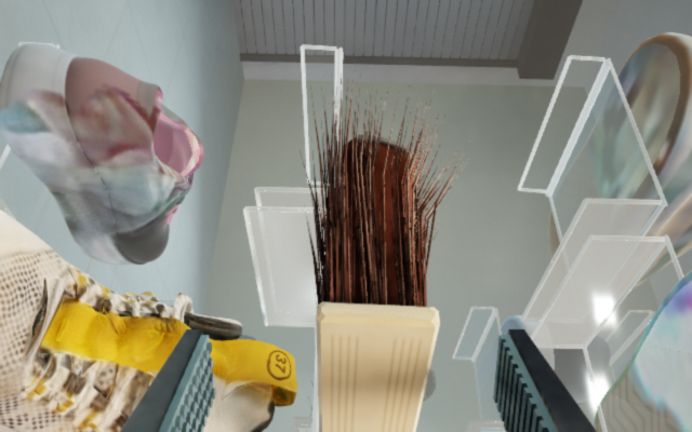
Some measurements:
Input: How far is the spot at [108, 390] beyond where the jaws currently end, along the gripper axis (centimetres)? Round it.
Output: Approx. 6 cm.
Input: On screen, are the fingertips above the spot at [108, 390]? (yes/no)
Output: Yes.
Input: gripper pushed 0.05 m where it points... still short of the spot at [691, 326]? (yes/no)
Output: Yes.
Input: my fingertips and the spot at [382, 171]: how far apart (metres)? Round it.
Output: 0.06 m.
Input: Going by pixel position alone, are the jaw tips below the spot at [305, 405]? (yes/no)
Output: No.
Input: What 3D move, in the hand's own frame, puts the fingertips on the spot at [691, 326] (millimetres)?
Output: The gripper should go 156 mm right, 38 mm down and 78 mm forward.
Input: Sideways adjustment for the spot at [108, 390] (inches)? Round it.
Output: Approximately 4 in left.
